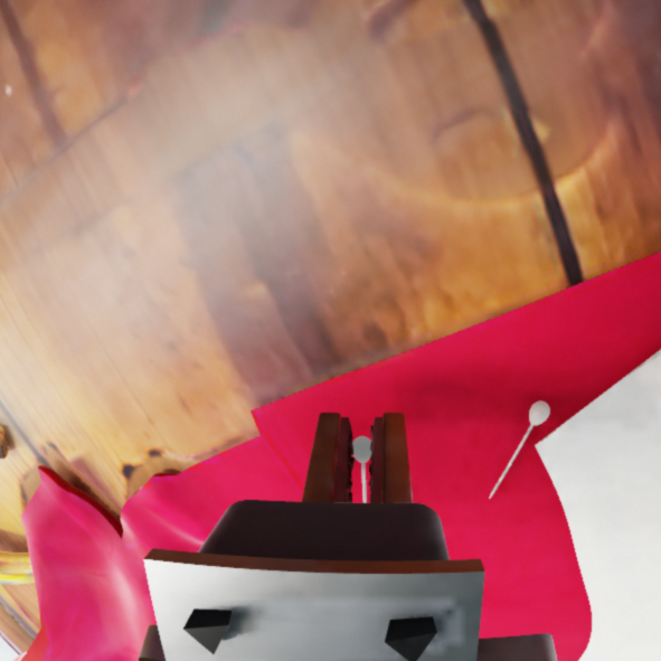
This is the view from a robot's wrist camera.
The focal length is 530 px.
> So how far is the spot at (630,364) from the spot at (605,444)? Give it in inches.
Looks like 1.1 inches.
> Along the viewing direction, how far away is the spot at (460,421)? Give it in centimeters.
Close to 15.3 centimeters.
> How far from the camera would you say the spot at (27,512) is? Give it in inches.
7.5 inches, roughly.
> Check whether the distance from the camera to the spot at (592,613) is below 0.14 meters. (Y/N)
N
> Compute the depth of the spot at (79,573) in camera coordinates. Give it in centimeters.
20.0 centimeters, roughly.
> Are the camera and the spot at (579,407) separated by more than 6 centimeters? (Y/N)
Y
